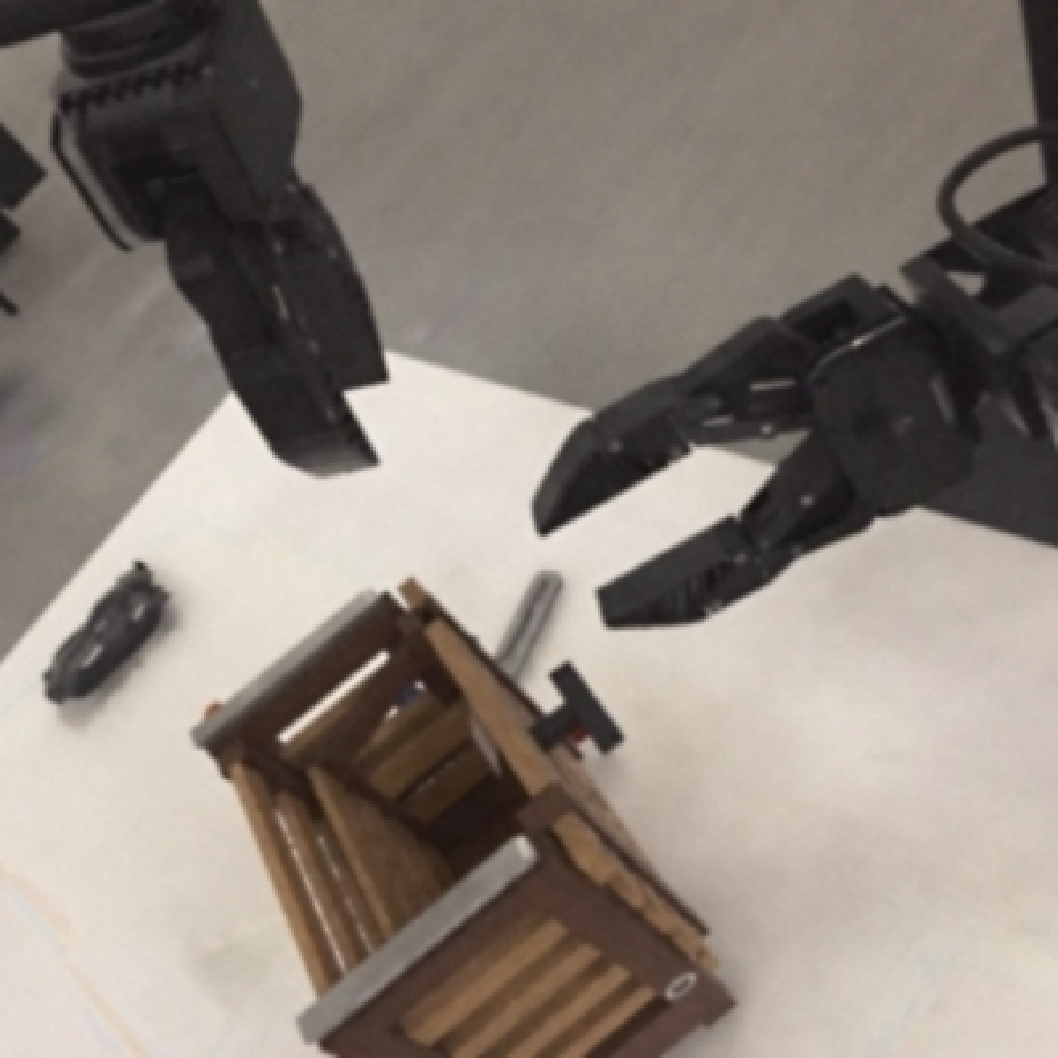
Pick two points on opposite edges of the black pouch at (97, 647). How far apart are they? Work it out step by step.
Real size ≈ 11.6 cm
Edges: (53, 700), (153, 584)
Apparent size = sqrt((153 - 53)^2 + (700 - 584)^2) = 153 px
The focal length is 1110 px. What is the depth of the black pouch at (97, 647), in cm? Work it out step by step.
Distance from the camera = focal length * real size / apparent size = 1110 * 11.6 / 153 = 84.2 cm
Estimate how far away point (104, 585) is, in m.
0.948
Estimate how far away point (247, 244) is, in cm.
36.9
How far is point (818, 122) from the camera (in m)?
2.105
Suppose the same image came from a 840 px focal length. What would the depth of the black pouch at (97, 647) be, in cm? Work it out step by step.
Distance from the camera = focal length * real size / apparent size = 840 * 11.6 / 153 = 63.7 cm
